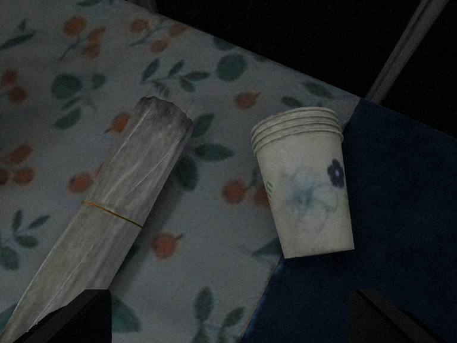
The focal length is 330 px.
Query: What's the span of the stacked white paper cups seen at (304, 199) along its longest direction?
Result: Around 4.1 inches
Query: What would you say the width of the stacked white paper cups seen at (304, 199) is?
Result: Around 2.3 inches
